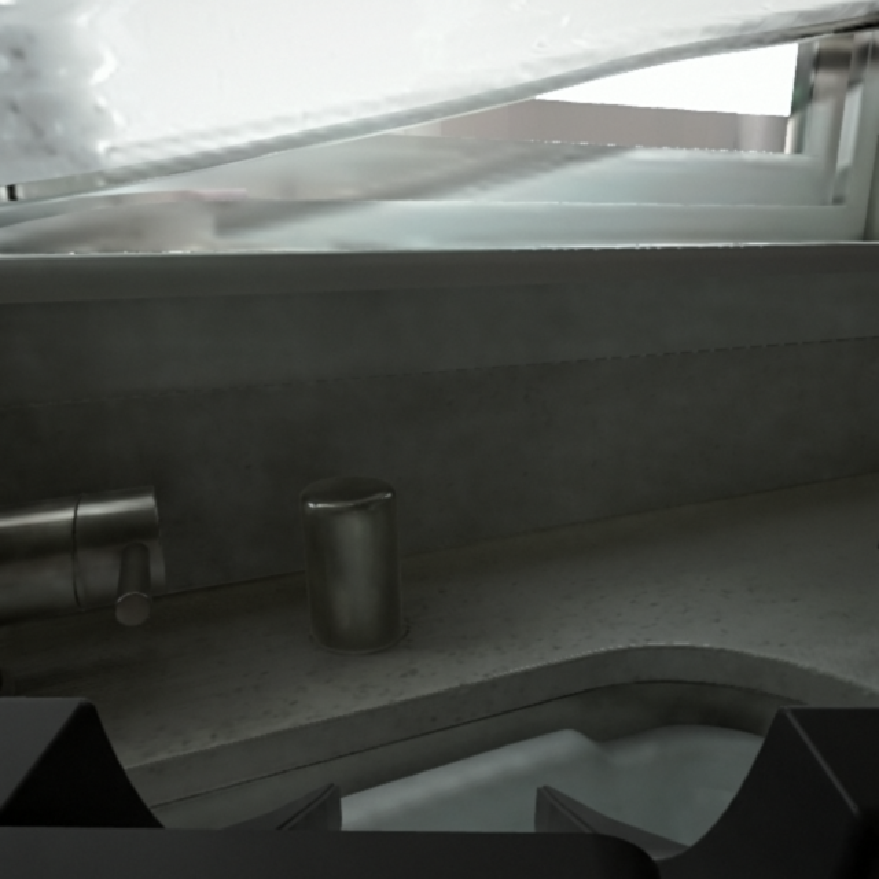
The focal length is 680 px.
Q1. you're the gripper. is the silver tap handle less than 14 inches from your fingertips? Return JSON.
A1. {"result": true}

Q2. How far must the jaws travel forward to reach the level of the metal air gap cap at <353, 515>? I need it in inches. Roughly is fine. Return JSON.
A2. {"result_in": 5}

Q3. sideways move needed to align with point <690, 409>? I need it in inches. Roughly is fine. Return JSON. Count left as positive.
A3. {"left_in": -6}

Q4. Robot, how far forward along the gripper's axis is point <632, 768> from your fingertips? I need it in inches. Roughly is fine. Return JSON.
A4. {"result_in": 4}

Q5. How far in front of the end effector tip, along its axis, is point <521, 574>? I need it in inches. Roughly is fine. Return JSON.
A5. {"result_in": 8}

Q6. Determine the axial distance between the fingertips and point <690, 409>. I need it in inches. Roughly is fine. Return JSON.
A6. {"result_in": 12}

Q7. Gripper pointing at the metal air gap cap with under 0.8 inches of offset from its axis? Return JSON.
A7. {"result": false}

